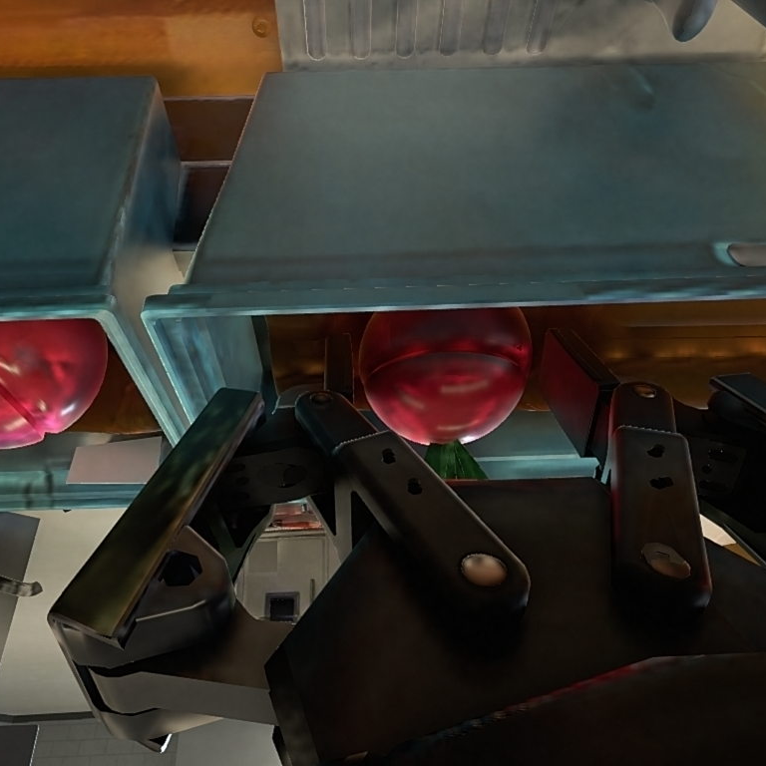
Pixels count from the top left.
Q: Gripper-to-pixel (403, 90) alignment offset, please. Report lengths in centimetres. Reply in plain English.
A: Needs 1.1 centimeters to the left and 7.3 centimeters up to point at pixel (403, 90).
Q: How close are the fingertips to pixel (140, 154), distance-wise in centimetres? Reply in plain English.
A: About 10.6 centimeters straight-line.
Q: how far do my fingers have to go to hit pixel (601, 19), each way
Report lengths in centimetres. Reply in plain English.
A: 7.4 centimeters to the right, 9.7 centimeters up and 10.7 centimeters forward from the fingertips.
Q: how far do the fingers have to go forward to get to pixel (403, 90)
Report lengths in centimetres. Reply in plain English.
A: 4.4 centimeters ahead.
